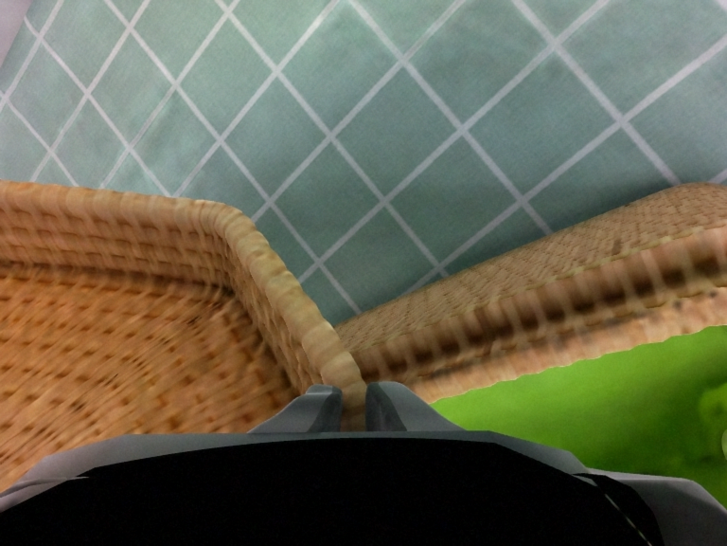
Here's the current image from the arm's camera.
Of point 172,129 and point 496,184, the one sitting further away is point 172,129.
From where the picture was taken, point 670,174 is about 21.8 centimeters away.
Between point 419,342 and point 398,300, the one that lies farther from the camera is point 398,300.
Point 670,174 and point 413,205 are 10.2 centimeters apart.
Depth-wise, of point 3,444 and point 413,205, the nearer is point 3,444.
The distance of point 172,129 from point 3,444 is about 21.0 centimeters.
